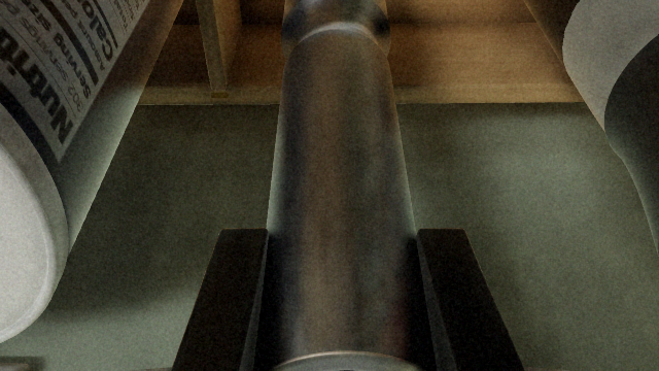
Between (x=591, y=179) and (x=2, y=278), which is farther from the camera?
(x=591, y=179)

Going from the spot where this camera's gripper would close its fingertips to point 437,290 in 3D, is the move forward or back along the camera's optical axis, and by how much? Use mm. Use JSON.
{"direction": "back", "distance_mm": 19}

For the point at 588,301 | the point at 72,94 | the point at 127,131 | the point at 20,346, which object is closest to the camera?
the point at 72,94

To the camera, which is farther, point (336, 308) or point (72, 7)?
point (72, 7)

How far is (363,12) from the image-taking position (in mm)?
127

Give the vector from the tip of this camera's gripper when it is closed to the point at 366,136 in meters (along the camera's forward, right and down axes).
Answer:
(0.003, 0.004, -0.023)

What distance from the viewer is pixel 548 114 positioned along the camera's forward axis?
0.22 m

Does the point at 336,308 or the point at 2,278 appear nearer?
the point at 336,308

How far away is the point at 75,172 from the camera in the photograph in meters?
0.09

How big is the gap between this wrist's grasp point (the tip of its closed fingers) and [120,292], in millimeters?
79

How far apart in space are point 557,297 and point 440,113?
8.6 centimetres

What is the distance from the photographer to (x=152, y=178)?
0.17 metres

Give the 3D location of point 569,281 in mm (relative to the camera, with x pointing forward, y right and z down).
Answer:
(160, 70, 28)

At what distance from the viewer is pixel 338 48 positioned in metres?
0.11

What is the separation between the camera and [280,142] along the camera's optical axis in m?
0.10

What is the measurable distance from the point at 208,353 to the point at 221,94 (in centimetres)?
12.9

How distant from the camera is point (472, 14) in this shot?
8.05 inches

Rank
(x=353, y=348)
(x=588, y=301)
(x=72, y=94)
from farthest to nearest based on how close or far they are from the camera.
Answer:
(x=588, y=301)
(x=72, y=94)
(x=353, y=348)

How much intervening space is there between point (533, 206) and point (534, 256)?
2.2cm

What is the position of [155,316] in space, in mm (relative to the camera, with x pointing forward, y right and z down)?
(138, -44, 33)

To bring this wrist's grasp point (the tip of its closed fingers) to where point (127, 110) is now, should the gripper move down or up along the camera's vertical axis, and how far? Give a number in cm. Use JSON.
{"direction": "up", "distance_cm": 3.0}

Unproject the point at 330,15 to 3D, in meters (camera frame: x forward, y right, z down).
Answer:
(0.124, 0.000, -0.038)

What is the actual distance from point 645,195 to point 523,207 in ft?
0.27

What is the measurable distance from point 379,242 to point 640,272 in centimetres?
12.8

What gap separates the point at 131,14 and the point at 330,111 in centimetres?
4.9

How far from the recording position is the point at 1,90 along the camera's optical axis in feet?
0.23

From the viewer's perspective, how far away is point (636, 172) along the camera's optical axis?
0.343 feet
